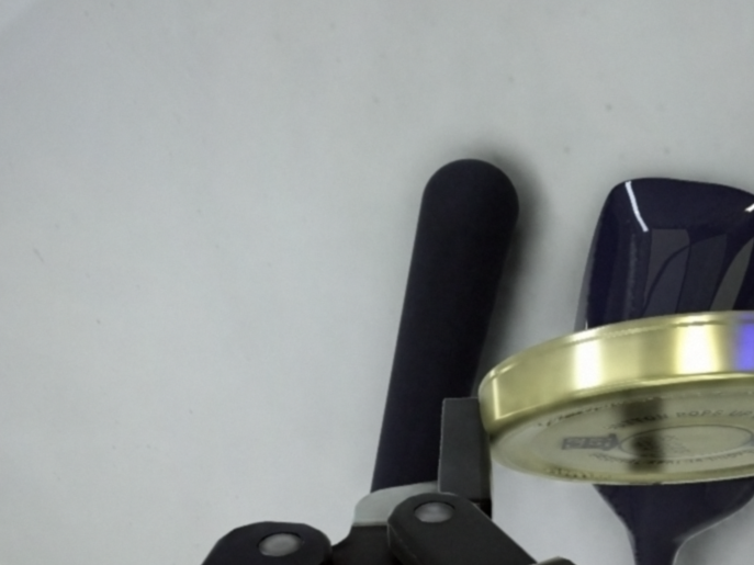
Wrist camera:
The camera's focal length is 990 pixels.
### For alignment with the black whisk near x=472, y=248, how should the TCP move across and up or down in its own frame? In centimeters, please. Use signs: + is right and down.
(-3.5, -1.4)

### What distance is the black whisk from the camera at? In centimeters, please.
23.3

